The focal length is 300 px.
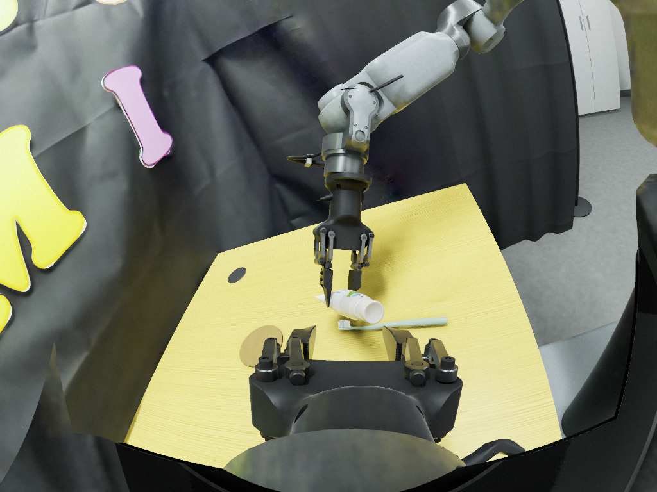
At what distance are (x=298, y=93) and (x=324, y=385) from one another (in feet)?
3.71

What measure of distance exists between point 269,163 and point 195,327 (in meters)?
0.72

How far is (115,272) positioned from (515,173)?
5.015 feet

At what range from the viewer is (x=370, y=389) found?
88 millimetres

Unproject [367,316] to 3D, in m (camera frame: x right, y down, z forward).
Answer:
(0.046, 0.082, 0.345)

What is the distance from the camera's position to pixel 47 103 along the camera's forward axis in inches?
16.50

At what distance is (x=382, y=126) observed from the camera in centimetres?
111.7

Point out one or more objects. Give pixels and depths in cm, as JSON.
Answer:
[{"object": "light green toothbrush", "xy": [430, 320], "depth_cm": 44.3}, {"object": "white toothpaste tube", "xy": [349, 305], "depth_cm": 38.2}]

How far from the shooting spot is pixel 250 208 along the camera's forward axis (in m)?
1.06

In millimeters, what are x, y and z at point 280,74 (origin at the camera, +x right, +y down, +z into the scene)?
(-183, -647, 1002)

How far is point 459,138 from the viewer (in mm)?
1134

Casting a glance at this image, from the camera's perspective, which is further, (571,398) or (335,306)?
(571,398)

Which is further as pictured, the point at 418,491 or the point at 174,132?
the point at 174,132

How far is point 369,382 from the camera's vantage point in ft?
0.39

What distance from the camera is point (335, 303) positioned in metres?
0.43

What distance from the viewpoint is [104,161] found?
55.2 centimetres

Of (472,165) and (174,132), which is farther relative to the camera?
(472,165)

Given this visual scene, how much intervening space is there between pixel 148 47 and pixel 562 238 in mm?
1979
